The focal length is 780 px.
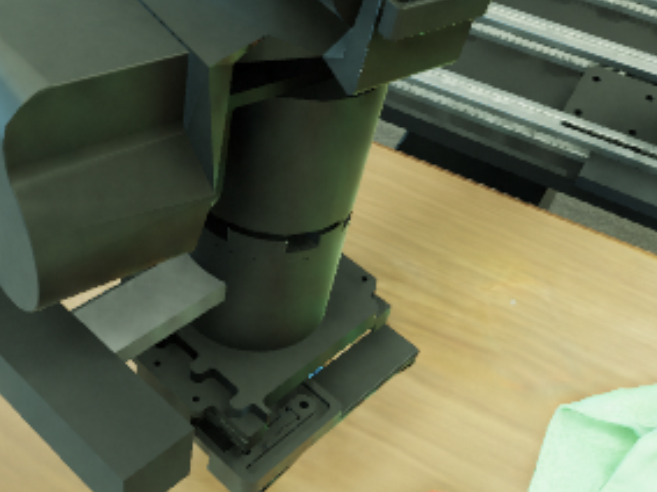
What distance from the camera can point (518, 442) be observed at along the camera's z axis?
390mm

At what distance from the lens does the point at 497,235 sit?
0.470 meters

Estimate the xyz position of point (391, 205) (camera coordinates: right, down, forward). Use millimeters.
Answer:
(37, -23, 480)

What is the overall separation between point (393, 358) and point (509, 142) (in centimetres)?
32.1

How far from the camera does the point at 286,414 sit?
278mm

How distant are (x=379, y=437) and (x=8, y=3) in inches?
10.88

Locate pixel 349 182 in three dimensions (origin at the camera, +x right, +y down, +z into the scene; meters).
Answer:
(0.006, -0.018, 0.238)

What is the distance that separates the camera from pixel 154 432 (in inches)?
8.15

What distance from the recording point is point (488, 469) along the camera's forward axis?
0.380 m

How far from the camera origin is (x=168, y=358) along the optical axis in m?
0.272

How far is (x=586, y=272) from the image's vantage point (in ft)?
1.498

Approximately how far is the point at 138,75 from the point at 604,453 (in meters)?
0.311

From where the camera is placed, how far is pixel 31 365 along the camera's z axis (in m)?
0.215

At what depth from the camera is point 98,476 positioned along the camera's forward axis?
8.13 inches

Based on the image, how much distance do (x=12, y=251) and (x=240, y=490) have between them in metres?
0.122

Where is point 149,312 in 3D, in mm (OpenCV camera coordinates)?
(-55, 21, 239)
